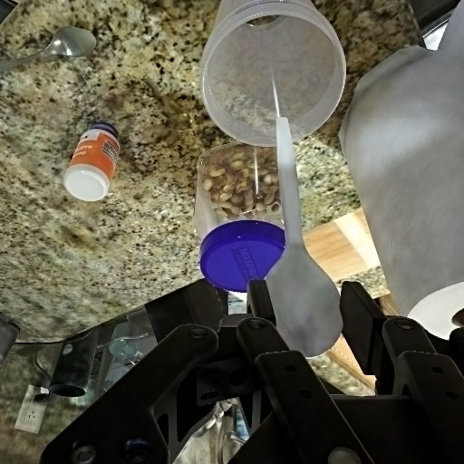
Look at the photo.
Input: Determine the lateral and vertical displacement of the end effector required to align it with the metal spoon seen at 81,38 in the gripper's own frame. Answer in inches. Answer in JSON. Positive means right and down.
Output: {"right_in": -7.4, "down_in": -6.5}
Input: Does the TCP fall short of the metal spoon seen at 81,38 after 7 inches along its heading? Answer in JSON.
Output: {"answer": true}
